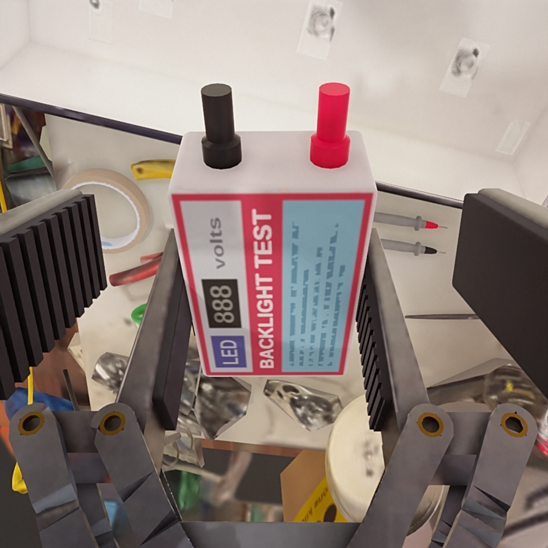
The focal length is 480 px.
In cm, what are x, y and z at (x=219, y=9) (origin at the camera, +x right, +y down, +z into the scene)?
(-4.3, -20.8, 37.4)

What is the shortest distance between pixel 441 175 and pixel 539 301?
1.349 ft

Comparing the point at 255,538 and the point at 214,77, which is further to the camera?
the point at 214,77

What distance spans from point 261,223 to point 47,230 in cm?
6.5

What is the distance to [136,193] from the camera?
0.466 metres

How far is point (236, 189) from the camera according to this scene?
125mm

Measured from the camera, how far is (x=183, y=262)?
144 mm

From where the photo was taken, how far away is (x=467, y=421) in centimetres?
11.6

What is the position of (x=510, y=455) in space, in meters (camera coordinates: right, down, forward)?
(0.053, 0.040, 0.106)

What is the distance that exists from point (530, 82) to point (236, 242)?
39.1cm

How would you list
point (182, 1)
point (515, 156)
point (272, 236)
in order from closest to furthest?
1. point (272, 236)
2. point (182, 1)
3. point (515, 156)

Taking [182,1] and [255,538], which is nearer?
[255,538]

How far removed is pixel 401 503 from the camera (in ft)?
0.327

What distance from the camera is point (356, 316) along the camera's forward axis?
0.160m

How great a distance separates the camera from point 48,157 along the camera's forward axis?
0.644m

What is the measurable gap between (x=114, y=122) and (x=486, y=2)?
31.6cm

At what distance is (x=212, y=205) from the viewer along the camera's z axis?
0.129m
